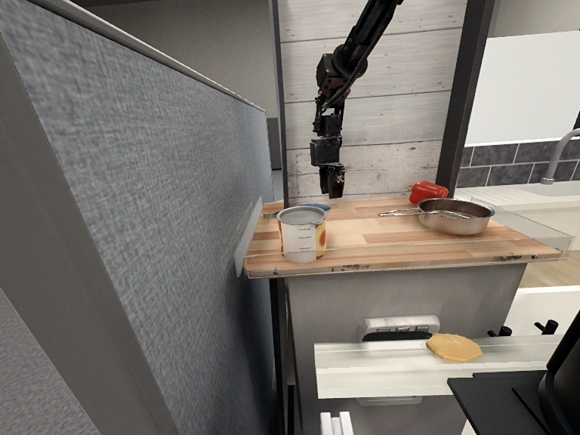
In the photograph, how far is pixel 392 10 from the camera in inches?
8.57

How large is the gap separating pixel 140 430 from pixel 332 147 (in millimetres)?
401

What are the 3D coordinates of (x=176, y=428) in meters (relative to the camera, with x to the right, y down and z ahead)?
(-0.094, 0.174, 0.186)

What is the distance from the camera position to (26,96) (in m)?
0.095

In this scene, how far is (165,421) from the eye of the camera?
6.80 inches

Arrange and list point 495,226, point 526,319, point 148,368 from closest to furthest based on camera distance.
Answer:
1. point 148,368
2. point 495,226
3. point 526,319

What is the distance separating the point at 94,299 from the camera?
0.393 ft

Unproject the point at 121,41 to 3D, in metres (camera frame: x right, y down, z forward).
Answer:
(-0.113, -0.118, 0.152)

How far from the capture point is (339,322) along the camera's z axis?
348 millimetres

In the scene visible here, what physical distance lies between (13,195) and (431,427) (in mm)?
688

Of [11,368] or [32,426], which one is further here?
[11,368]

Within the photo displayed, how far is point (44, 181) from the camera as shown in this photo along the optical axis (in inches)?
3.91

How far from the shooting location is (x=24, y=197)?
9.5cm

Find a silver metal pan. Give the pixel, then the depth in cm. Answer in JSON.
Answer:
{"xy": [448, 209], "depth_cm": 40.2}

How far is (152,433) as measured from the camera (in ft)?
0.533

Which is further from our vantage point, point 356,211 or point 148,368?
point 356,211

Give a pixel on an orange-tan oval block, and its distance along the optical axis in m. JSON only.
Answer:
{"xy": [451, 347], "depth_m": 0.166}

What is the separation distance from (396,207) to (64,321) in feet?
1.567

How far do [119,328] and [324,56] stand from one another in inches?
14.09
